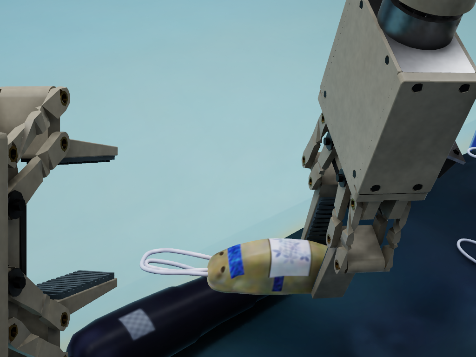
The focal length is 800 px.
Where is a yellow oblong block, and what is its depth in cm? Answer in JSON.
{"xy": [268, 268], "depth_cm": 49.1}
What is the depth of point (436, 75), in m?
0.355
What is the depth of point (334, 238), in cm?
45.1
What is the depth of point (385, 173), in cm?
39.3
